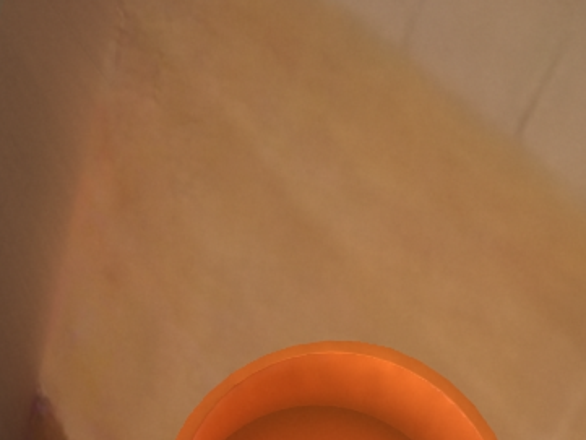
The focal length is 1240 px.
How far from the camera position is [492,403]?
1.536 metres

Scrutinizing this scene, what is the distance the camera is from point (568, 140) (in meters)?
1.476

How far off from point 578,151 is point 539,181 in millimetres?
68

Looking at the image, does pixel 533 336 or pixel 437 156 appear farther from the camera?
pixel 437 156

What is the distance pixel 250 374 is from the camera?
0.120m

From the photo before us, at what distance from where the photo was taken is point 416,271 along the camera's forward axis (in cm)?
168.7

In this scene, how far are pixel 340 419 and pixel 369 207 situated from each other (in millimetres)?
1661

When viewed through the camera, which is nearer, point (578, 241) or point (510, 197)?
point (578, 241)

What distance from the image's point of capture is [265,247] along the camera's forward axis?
2.018 meters

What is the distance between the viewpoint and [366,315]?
1770 millimetres

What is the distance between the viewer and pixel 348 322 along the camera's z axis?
180.5 cm

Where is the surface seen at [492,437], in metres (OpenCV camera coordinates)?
(0.019, 0.021, 0.119)

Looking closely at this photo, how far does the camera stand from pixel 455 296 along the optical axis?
1.615 m

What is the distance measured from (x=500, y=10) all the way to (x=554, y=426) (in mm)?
528

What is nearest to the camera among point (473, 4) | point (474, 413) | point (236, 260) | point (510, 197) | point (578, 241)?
point (474, 413)

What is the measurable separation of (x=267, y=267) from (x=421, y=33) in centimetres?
48.6

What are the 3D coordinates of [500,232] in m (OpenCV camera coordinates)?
(0.257, 0.016, 1.556)

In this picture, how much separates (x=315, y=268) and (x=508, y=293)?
0.424 m

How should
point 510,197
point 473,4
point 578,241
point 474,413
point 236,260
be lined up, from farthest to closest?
point 236,260 → point 473,4 → point 510,197 → point 578,241 → point 474,413

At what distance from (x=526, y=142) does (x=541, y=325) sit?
8.90 inches

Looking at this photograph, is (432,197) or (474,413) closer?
(474,413)

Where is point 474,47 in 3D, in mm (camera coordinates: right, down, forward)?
(237, -225, 1636)

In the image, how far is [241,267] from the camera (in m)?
2.077
